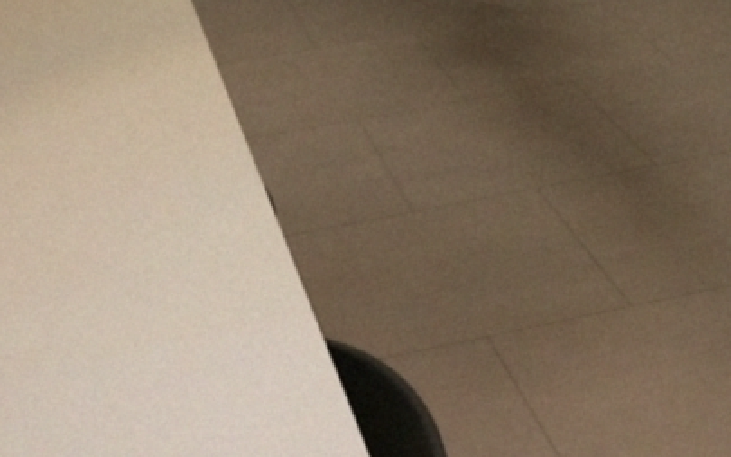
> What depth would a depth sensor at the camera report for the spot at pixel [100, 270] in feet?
Approximately 4.4 feet
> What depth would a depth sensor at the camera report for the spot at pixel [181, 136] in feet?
Approximately 5.3 feet
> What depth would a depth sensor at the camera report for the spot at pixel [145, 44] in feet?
Approximately 6.2 feet
